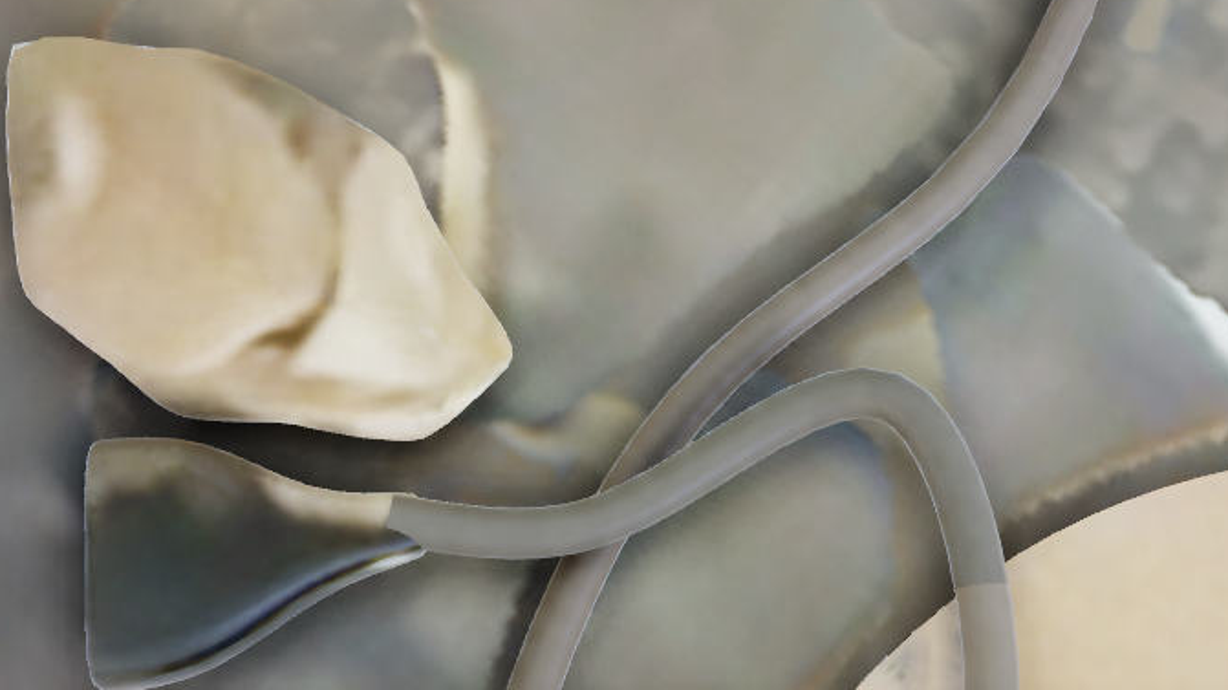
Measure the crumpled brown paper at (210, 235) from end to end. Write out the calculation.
Real span: about 6.1 cm
Opposite edges: (12, 213), (457, 263)
Apparent span = sqrt((457 - 12)^2 + (263 - 213)^2) = 448 px
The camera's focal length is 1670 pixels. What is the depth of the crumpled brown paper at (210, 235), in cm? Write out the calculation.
Depth = focal length * real span / apparent span = 1670 * 6.1 / 448 = 22.7 cm
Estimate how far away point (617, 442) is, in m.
0.232
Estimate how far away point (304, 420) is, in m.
0.226
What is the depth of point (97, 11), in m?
0.258
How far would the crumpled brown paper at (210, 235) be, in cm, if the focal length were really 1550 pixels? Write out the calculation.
Depth = focal length * real span / apparent span = 1550 * 6.1 / 448 = 21.1 cm
